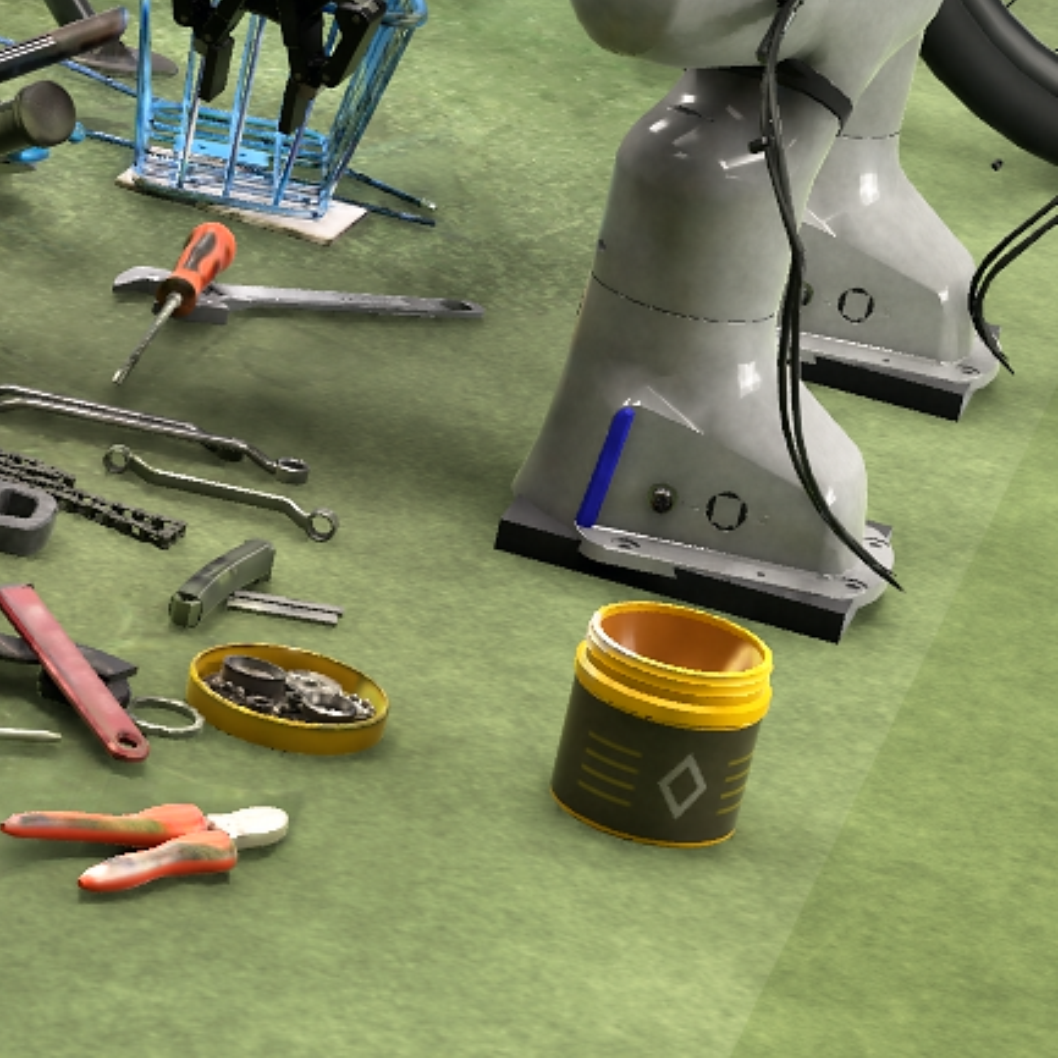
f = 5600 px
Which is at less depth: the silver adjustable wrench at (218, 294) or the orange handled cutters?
orange handled cutters
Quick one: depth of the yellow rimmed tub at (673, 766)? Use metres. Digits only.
2.80
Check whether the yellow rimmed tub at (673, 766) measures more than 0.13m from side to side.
No
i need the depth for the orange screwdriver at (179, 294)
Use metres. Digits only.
3.41
